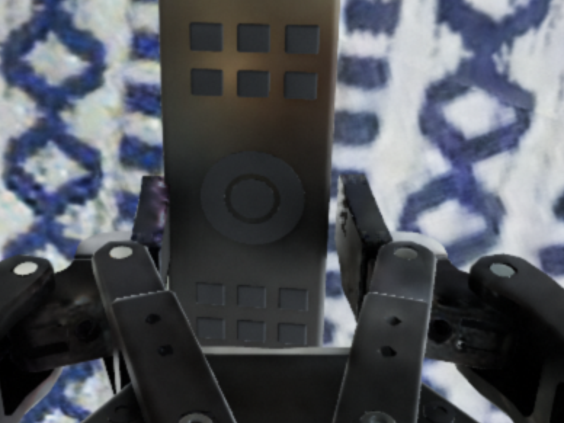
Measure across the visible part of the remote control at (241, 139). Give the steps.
True span: about 4.1 cm
Edge pixels: (162, 139), (332, 139)
Apparent span = 332 - 162 = 170 px
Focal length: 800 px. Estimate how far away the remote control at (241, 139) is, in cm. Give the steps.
Depth = focal length * true span / apparent span = 800 * 4.1 / 170 = 19.3 cm
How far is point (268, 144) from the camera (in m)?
0.194
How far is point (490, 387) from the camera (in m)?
0.162
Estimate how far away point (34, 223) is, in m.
0.307
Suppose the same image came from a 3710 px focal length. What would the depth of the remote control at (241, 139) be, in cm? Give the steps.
Depth = focal length * true span / apparent span = 3710 * 4.1 / 170 = 89.5 cm
